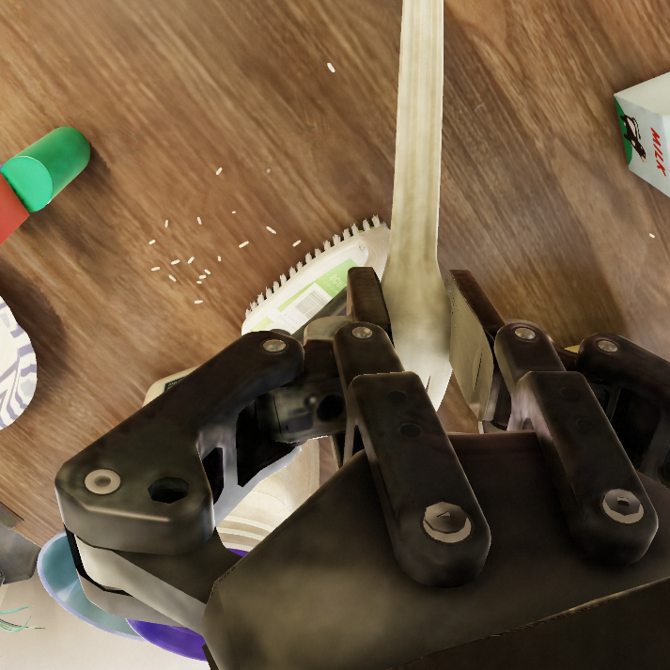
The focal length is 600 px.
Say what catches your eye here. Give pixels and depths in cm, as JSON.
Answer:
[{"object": "white container", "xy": [669, 133], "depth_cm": 26.3}, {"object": "green cylinder", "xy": [70, 151], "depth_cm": 27.2}, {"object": "beige utensil", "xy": [407, 290], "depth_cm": 16.0}]

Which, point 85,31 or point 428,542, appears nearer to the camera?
point 428,542

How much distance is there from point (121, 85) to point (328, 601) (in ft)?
0.957

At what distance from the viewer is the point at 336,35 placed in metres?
0.278

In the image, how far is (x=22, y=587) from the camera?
56.35 inches

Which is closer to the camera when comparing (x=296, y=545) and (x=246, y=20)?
(x=296, y=545)

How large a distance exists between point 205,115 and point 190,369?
161 mm

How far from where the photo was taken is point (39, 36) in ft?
0.857

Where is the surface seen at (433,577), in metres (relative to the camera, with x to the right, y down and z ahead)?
(0.012, 0.030, 0.068)

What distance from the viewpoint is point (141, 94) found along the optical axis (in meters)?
0.286

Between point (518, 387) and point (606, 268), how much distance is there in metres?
0.302

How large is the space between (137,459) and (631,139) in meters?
0.329

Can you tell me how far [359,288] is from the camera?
0.150 m

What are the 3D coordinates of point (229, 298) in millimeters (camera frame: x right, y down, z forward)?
(-64, -22, 358)

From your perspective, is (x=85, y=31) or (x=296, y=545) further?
(x=85, y=31)

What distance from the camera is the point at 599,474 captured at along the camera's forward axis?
0.262ft

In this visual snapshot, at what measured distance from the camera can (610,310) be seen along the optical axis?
38.7cm

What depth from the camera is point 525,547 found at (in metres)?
0.075
